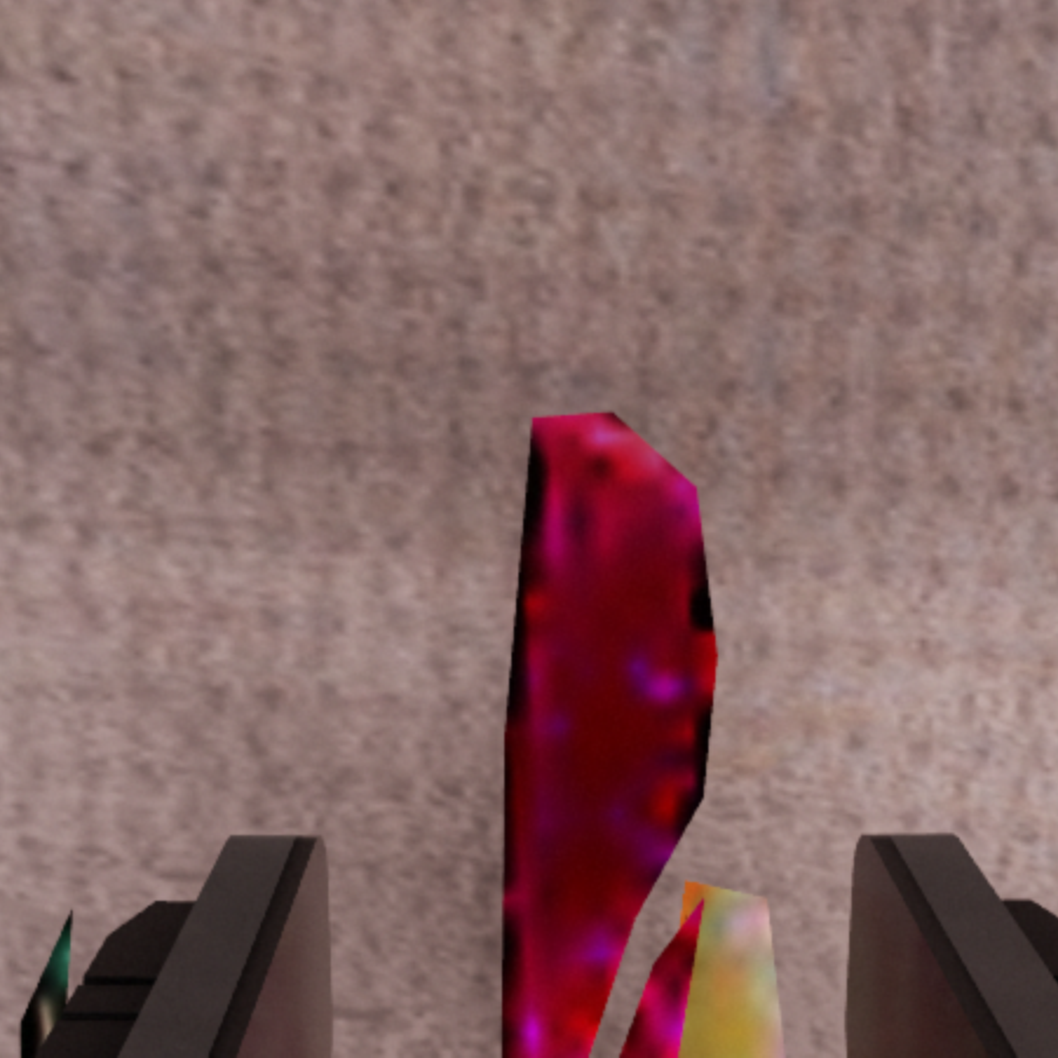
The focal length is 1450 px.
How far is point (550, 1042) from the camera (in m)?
0.117
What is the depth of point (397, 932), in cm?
19.7
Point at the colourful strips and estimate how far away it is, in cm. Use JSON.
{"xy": [587, 862], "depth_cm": 11.4}
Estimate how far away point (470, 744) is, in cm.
19.2
